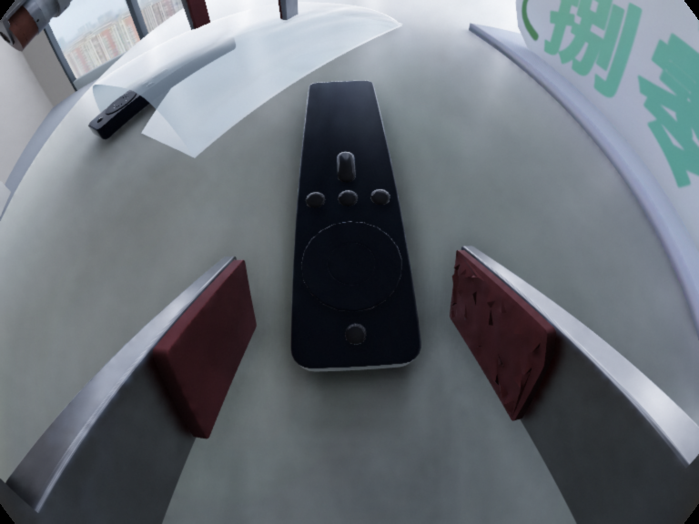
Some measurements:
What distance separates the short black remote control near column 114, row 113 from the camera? Around 151 millimetres
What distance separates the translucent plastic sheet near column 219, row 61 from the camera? Around 134 millimetres
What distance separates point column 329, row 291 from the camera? Around 84 millimetres
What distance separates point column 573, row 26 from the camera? Around 141 millimetres
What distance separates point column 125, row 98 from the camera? Around 159 millimetres
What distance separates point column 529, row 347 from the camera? Around 41 millimetres
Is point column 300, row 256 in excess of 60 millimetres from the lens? Yes
